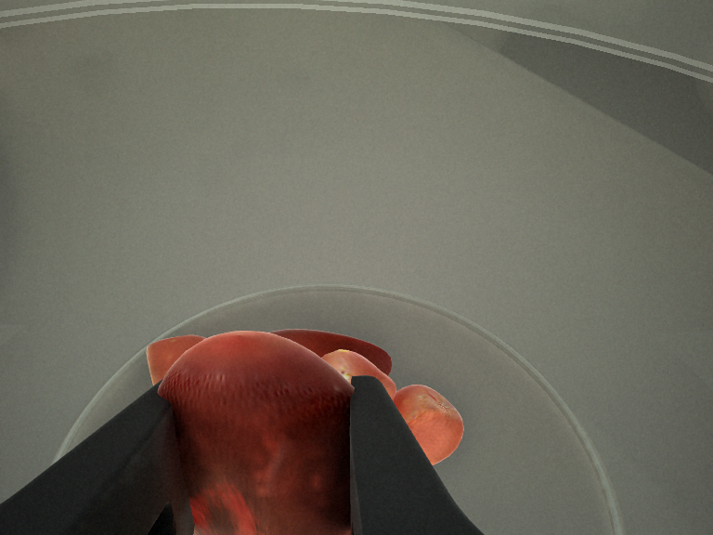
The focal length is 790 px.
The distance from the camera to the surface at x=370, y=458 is 69 mm.
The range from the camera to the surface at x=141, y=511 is 73 mm.
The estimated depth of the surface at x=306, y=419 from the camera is 81 mm.
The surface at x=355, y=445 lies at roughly 72 mm from the camera.
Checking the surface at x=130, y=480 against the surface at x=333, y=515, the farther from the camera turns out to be the surface at x=333, y=515.
